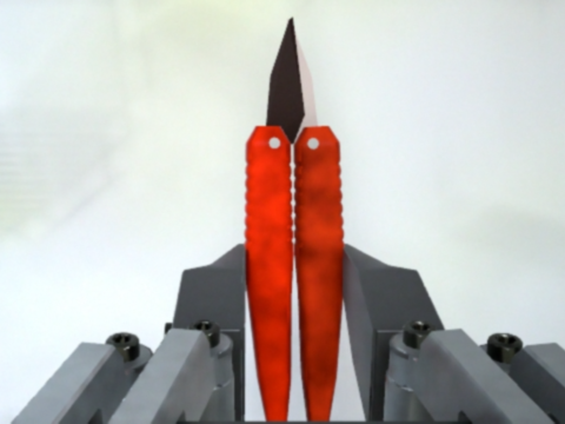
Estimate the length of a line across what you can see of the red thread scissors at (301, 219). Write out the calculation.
True size ≈ 2.3 cm
Edges: (244, 219), (343, 219)
Size in pixels = 343 - 244 = 99 px
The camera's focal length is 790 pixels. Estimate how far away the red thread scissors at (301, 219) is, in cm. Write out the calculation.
Depth = focal length × true size / size in pixels = 790 × 2.3 / 99 = 18.4 cm
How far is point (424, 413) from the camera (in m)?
0.128
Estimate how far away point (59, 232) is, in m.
0.255
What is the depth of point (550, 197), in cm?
23.5
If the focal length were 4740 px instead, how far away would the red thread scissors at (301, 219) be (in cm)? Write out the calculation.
Depth = focal length × true size / size in pixels = 4740 × 2.3 / 99 = 110.1 cm
